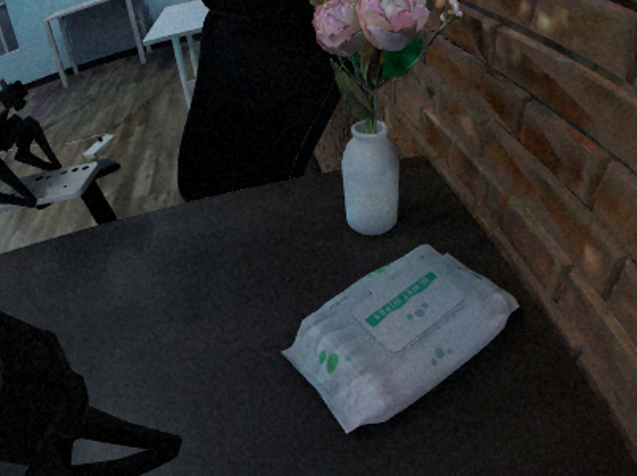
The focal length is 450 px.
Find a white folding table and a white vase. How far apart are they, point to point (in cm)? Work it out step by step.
White folding table: at (173, 16), depth ~ 173.7 cm
White vase: at (362, 203), depth ~ 49.6 cm
Gap in the image plane ~ 133.6 cm
Depth gap = 173.7 - 49.6 = 124.1 cm
Total distance = sqrt(gap in the image plane**2 + depth gap**2) = sqrt(133.6**2 + 124.1**2) = 182.3 cm
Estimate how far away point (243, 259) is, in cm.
51.7
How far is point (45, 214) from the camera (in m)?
2.00
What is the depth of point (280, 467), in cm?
33.8
